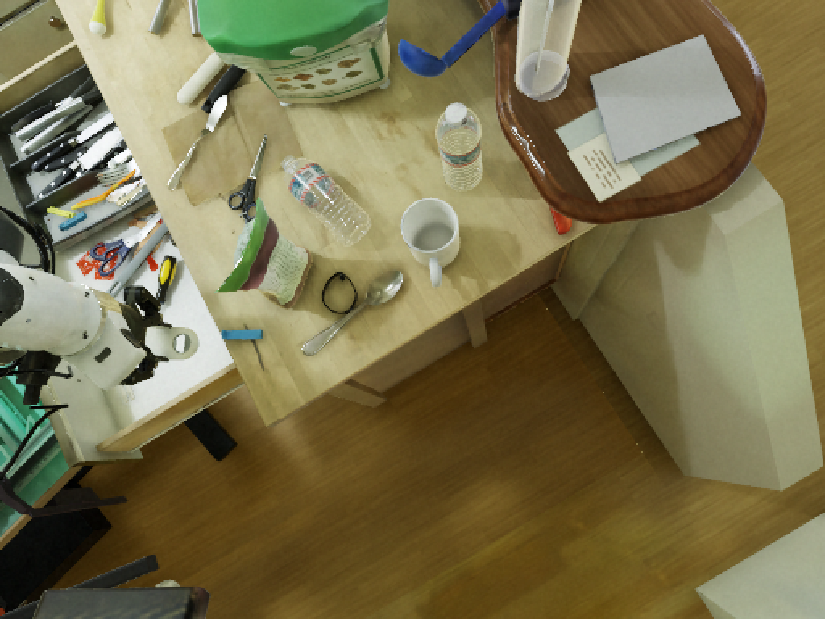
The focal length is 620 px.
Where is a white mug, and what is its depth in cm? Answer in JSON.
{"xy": [440, 228], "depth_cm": 97.4}
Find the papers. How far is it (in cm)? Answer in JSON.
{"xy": [688, 99], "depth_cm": 80.8}
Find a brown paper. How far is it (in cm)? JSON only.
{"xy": [258, 112], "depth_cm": 106.7}
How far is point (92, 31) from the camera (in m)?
1.130
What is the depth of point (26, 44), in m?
1.766
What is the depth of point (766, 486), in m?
1.170
